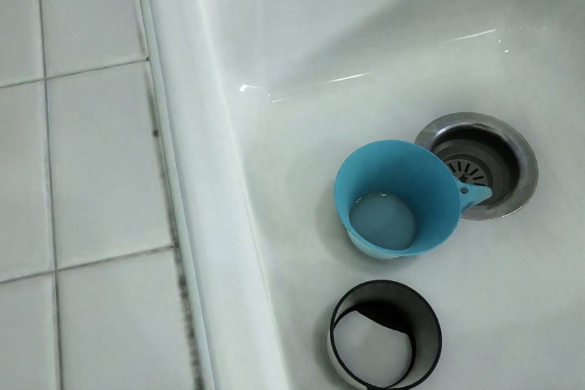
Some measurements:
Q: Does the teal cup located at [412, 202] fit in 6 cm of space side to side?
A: no
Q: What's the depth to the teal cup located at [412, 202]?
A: The teal cup located at [412, 202] sits about 44.2 cm away.
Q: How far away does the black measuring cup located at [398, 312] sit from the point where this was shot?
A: Its depth is about 41.2 cm.
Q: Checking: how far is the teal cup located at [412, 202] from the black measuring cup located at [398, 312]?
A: Approximately 9.6 cm.
